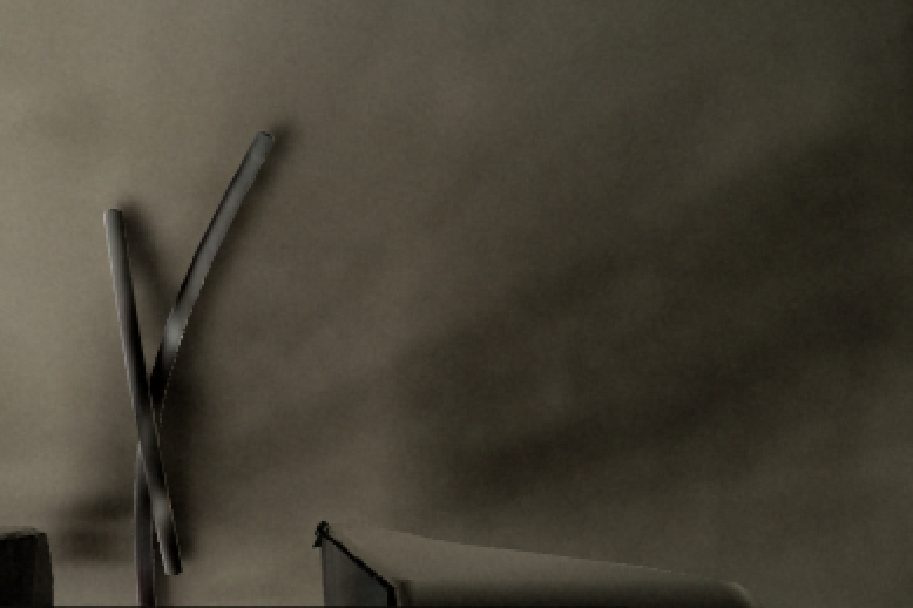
If you compare the dark crossing wires and the surface at column 597, row 289, the one nearest the gripper jaws is the dark crossing wires.
The displacement from the fingertips to the surface at column 775, row 449 in the end-effector frame is 6.5 centimeters right, 1.1 centimeters up and 1.1 centimeters forward.
